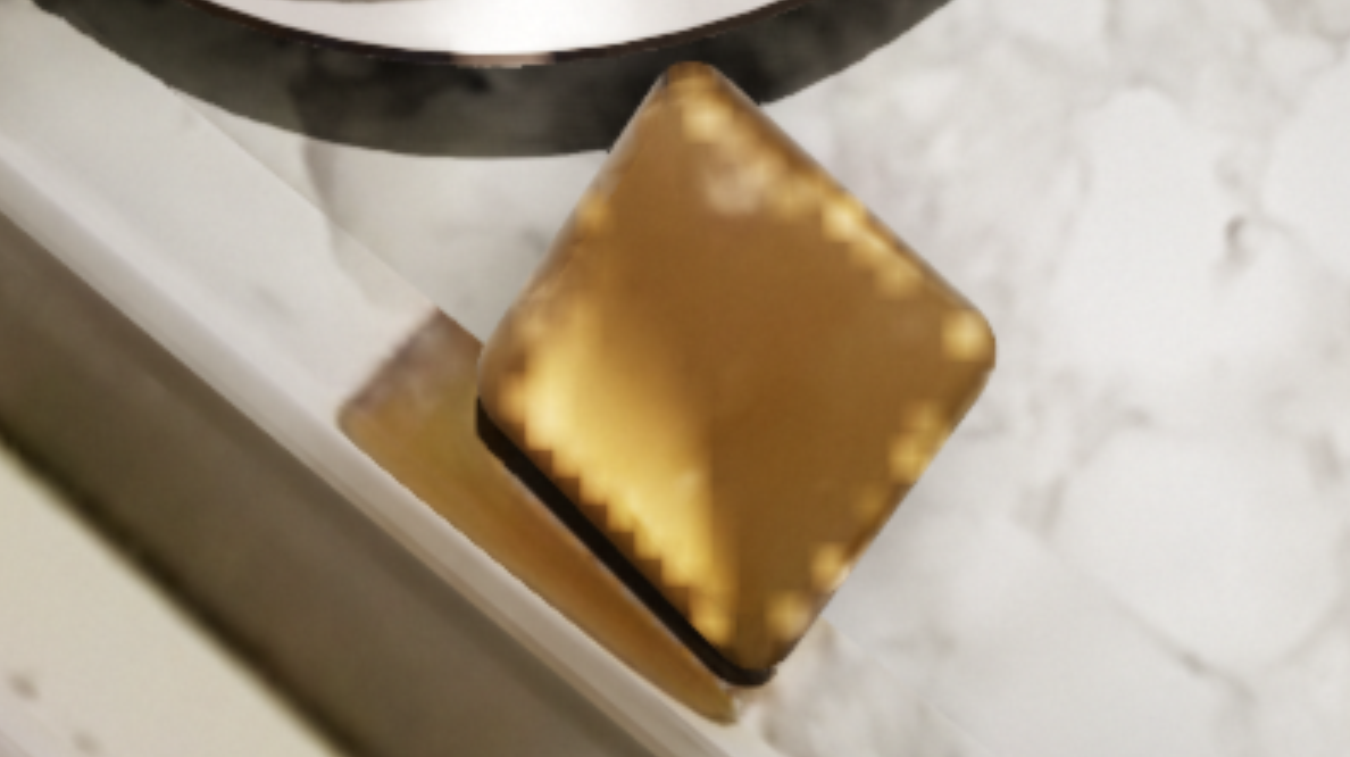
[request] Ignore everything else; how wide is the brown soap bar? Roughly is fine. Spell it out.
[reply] Four centimetres
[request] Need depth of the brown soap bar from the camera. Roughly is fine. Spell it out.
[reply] Fifteen centimetres
